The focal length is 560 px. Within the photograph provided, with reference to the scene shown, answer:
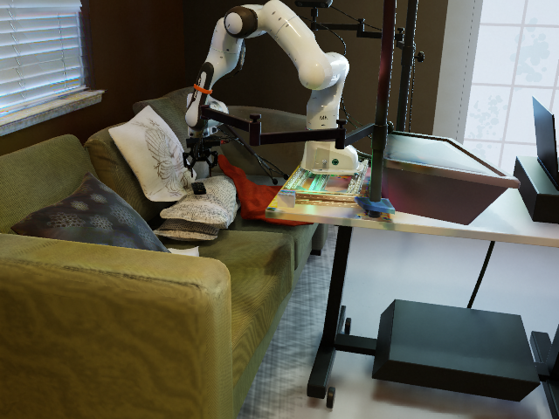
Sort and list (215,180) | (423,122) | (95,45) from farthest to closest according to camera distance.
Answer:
(423,122)
(95,45)
(215,180)

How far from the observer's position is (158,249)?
6.349 ft

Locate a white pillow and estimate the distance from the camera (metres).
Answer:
(162, 169), 2.280 metres

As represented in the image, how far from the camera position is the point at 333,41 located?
11.509ft

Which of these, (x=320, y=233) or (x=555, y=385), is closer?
(x=555, y=385)

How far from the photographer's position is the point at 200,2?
362.1 cm

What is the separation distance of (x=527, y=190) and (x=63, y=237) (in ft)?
4.690

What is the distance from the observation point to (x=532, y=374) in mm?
1894

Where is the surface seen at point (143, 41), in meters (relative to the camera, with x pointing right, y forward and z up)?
(-0.774, 3.194, 0.958)

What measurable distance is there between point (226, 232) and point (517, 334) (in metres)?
1.195

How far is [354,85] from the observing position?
357.1cm

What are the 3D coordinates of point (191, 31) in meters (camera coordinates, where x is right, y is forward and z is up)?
(-0.579, 3.702, 1.173)

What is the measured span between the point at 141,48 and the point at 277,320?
1766mm

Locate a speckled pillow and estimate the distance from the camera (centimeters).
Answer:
[218,212], 219.2 centimeters

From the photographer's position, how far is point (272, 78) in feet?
12.073

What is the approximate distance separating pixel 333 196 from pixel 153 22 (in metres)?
2.059

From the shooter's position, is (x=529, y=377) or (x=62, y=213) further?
(x=529, y=377)

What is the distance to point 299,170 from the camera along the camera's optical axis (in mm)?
2013

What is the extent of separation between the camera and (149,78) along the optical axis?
331.4cm
